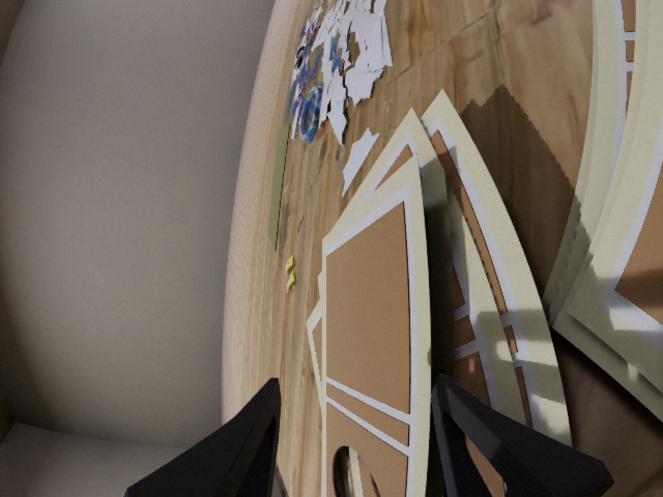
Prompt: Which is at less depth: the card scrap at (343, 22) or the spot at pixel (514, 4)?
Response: the spot at pixel (514, 4)

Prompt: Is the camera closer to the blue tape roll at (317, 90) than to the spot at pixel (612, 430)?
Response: no

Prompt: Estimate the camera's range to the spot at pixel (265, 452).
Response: approx. 9 centimeters

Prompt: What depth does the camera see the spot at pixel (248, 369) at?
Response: approx. 101 centimeters

